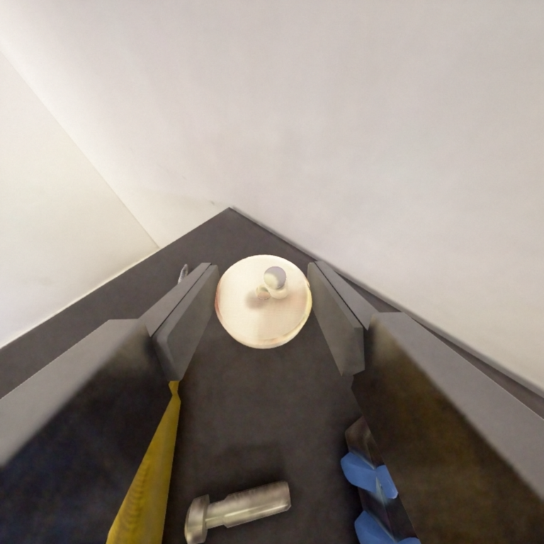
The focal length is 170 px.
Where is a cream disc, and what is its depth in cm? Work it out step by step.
Location: (273, 315)
Opposite edges: (229, 334), (296, 267)
Apparent size = sqrt((296 - 229)^2 + (334 - 267)^2) = 95 px
Actual size: about 4.0 cm
Distance = focal length * actual size / apparent size = 170 * 4.0 / 95 = 7.2 cm
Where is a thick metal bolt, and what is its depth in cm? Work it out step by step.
Location: (234, 513)
Opposite edges: (185, 525), (288, 490)
Apparent size = sqrt((288 - 185)^2 + (525 - 490)^2) = 109 px
Actual size: about 3.8 cm
Distance = focal length * actual size / apparent size = 170 * 3.8 / 109 = 5.9 cm
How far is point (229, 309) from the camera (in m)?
0.066
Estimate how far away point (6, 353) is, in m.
0.098
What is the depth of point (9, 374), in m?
0.092
